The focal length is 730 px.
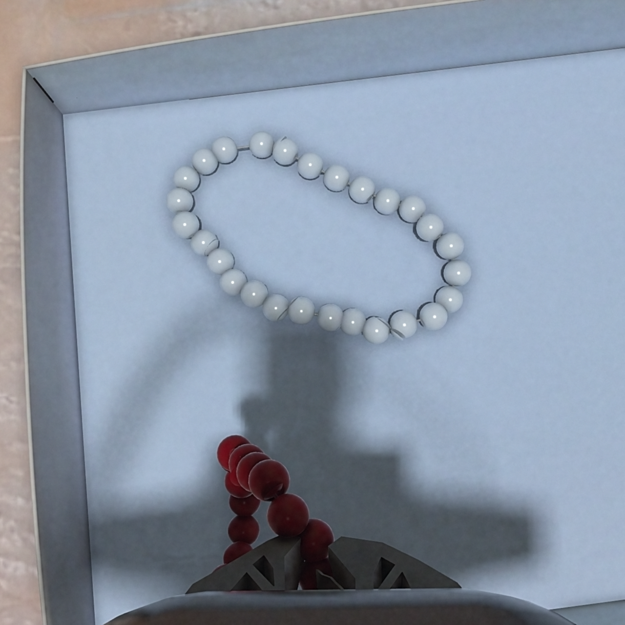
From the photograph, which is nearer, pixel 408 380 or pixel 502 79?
pixel 408 380

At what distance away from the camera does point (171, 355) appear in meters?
0.268

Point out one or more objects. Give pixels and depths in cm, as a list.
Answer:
- white bead bracelet (413, 204): 26.7 cm
- red bead bracelet (268, 477): 16.7 cm

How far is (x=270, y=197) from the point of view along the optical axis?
0.280 meters

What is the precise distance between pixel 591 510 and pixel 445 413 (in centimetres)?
6.1

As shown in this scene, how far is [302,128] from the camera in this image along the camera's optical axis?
285 millimetres

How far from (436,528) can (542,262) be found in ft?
0.346

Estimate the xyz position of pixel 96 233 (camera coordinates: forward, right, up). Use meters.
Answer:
(0.277, -0.082, 0.030)

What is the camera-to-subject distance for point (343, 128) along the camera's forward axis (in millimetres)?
285

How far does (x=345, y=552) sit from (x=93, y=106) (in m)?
0.206

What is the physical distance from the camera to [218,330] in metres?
0.270

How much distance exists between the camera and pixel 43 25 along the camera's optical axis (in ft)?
0.944

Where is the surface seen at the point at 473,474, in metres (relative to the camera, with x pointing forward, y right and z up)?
(0.259, 0.057, -0.058)

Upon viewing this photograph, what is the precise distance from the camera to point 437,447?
261 millimetres

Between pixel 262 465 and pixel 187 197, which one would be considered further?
pixel 187 197

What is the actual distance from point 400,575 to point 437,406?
124 mm

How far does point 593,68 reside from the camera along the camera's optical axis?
11.38 inches

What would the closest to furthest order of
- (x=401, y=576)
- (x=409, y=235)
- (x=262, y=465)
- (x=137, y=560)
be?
(x=401, y=576), (x=262, y=465), (x=137, y=560), (x=409, y=235)
